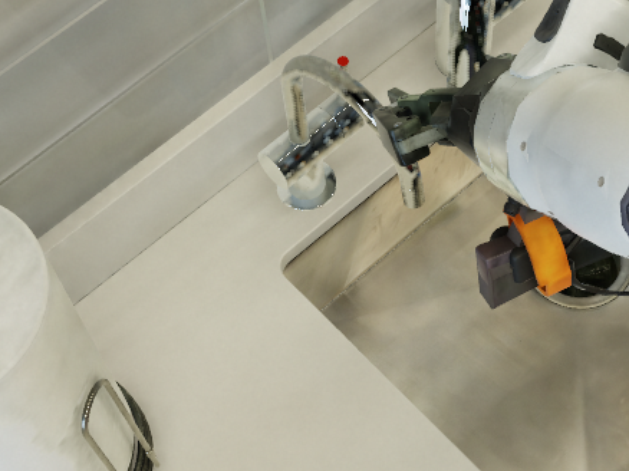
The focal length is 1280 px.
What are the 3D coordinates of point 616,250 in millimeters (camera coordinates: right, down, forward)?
(150, 7, 634)

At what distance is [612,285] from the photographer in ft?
4.307

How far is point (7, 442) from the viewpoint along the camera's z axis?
0.830 m

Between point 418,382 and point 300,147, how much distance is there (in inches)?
11.59

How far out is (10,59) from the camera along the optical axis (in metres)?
0.889

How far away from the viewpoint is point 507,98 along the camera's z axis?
2.356ft

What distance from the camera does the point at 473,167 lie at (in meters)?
1.337

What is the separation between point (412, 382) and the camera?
1266mm

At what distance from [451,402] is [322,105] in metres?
0.330

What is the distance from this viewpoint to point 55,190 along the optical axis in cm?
103.0

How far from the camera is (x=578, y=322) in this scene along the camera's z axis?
1.294 meters

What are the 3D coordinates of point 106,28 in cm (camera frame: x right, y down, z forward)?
(-15.2, -15.2, 93.8)
